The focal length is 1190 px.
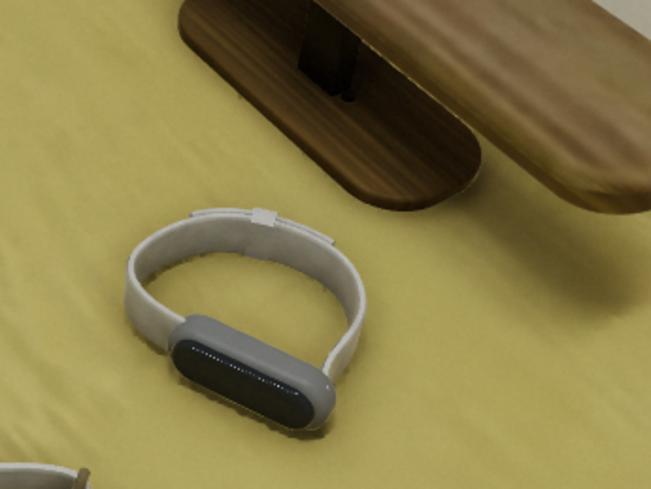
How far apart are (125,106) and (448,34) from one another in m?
0.119

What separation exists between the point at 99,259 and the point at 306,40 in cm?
11.5

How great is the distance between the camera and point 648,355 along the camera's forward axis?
36.7cm

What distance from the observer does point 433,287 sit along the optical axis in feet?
1.224

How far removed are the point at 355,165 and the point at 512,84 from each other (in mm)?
72

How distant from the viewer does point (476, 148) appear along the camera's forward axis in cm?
41.3

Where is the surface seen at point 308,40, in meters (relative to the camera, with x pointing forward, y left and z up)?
(0.419, 0.006, 0.070)

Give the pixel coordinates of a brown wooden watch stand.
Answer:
[510, 27]

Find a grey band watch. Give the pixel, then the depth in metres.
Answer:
(210, 365), 0.319 metres

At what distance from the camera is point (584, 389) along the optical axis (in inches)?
13.92

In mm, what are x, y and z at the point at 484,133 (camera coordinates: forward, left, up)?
(347, -45, 31)

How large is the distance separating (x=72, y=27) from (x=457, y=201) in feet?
0.511

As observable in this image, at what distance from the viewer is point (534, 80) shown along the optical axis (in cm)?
34.2

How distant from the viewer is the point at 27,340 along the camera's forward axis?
333 mm

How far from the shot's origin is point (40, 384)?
0.323 meters

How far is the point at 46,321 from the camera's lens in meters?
0.339
